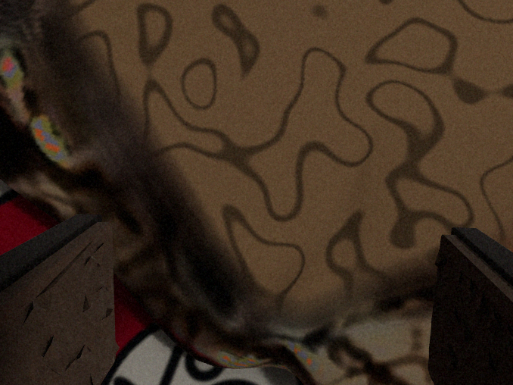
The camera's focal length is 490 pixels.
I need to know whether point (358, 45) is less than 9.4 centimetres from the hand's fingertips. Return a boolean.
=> False
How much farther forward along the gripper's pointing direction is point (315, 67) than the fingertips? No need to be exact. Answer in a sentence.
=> Along the gripper's pointing direction, point (315, 67) lies ahead of the fingertips by 7 inches.
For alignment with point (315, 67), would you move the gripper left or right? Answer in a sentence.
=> Horizontally, point (315, 67) is offset from the gripper to the right.
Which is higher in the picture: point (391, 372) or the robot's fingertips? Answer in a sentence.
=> In the picture, the robot's fingertips appear higher than point (391, 372).
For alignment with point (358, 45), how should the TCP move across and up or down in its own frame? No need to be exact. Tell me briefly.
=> Go 1 inch to the right and 2 inches up.
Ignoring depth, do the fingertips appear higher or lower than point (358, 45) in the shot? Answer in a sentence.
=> The fingertips are lower in the shot.
